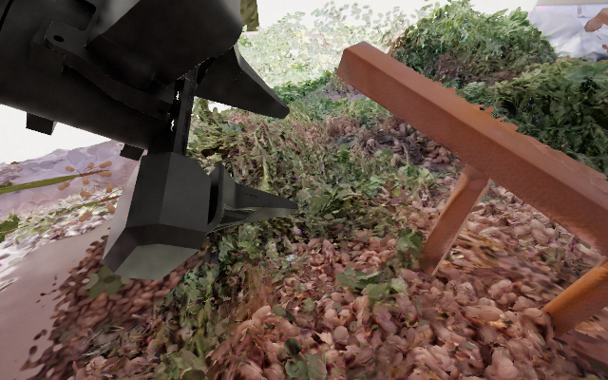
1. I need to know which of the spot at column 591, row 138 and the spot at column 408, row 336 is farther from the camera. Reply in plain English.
It would be the spot at column 591, row 138.
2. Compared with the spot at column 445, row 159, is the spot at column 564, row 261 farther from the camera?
No.
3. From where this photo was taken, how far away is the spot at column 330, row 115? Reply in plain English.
It's about 90.5 centimeters away.
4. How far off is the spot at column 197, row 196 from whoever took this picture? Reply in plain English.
The depth is 12.2 centimeters.
